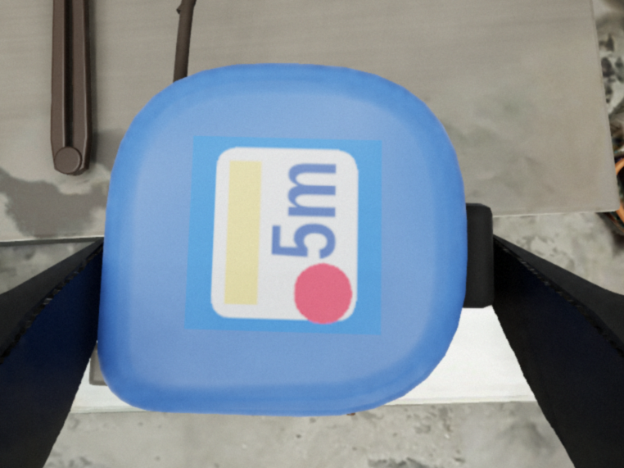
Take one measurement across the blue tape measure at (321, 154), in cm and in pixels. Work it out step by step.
Real size ≈ 5.4 cm
Edges: (125, 133), (460, 169)
Size in pixels = √((460 - 125)² + (169 - 133)²) = 337 px
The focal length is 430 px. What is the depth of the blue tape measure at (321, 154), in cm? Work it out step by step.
Depth = focal length × real size / size in pixels = 430 × 5.4 / 337 = 6.9 cm
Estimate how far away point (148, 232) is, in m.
0.068
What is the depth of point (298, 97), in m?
0.070
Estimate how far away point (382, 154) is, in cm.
6.9
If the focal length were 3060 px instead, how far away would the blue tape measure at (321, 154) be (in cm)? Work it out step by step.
Depth = focal length × real size / size in pixels = 3060 × 5.4 / 337 = 49.0 cm
